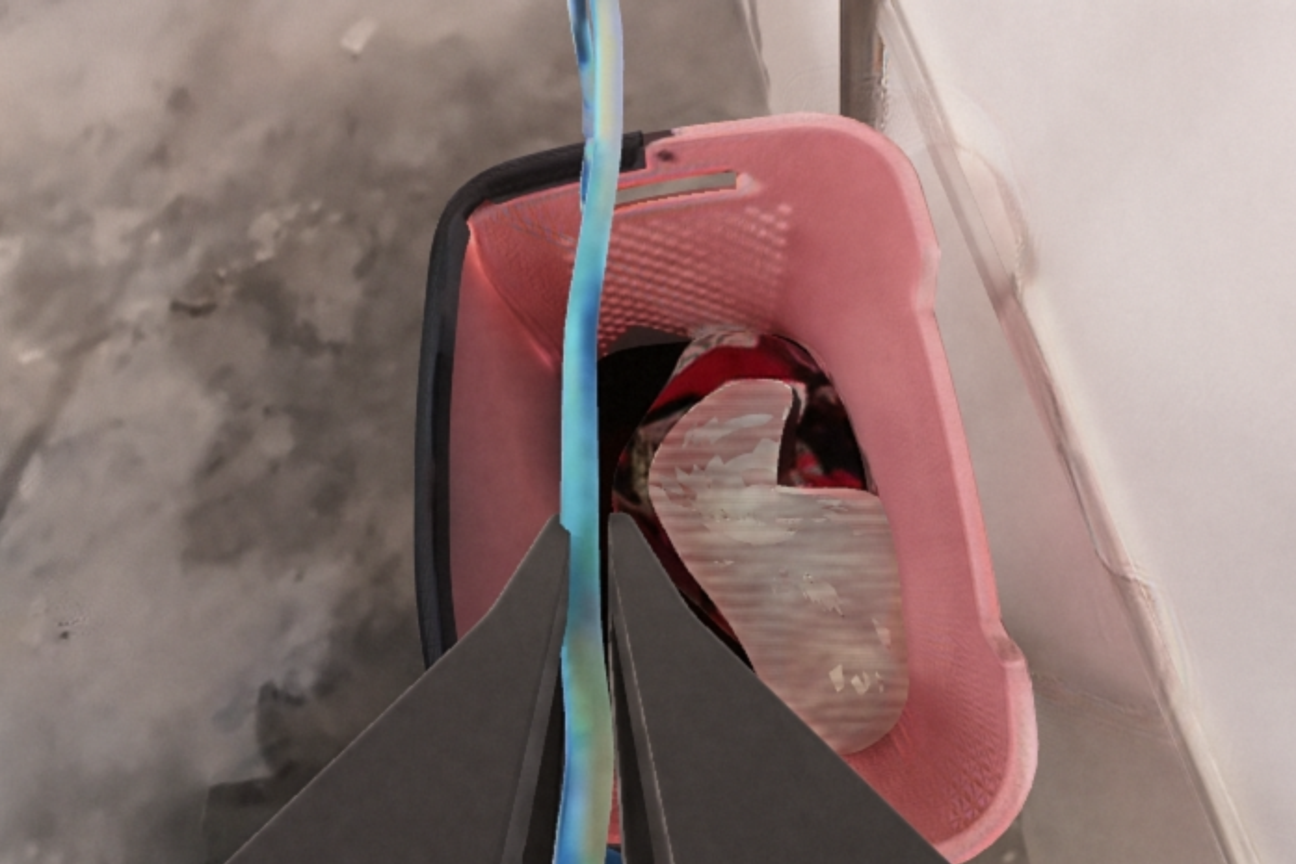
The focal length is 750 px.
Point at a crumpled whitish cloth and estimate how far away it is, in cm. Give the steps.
Position in the image: (705, 493)
Edges: (697, 403), (901, 714)
Apparent size = √((901 - 697)² + (714 - 403)²) = 372 px
Actual size ≈ 27.2 cm
Distance = focal length · actual size / apparent size = 750 · 27.2 / 372 = 54.8 cm
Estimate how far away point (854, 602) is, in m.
0.54
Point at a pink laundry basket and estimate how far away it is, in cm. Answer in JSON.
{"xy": [761, 249], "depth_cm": 55.9}
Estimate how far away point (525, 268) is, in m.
0.53
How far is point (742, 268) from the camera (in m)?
0.58
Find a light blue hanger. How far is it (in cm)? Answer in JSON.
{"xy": [584, 729], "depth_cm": 8.6}
